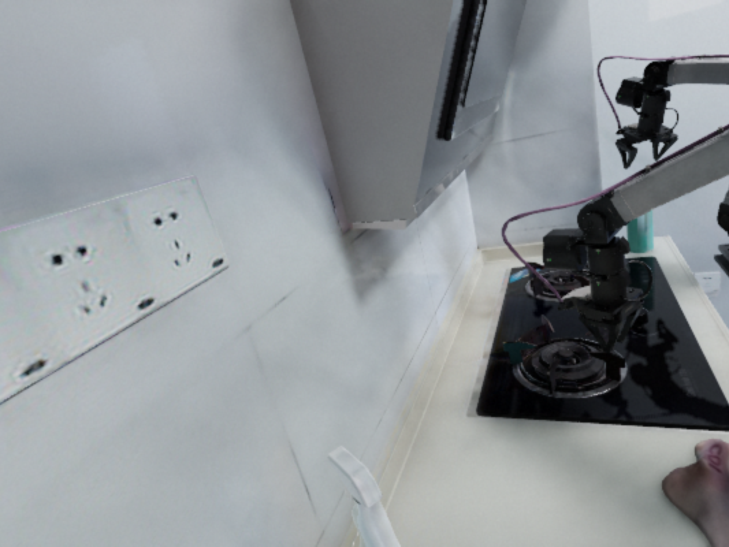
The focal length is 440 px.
Question: Determine whether the white wall socket at pixel (152, 234) is positioned at a distance of less than 20 cm from the camera. (yes/no)
Answer: no

Question: how far away is the point at (592, 416) from the camera in this shot
Measure in cm.
Answer: 76.2

Question: For this image, is the camera closer to the gas hob at pixel (532, 335) or not, when compared with the range hood at pixel (490, 60)? (yes/no)
Answer: no

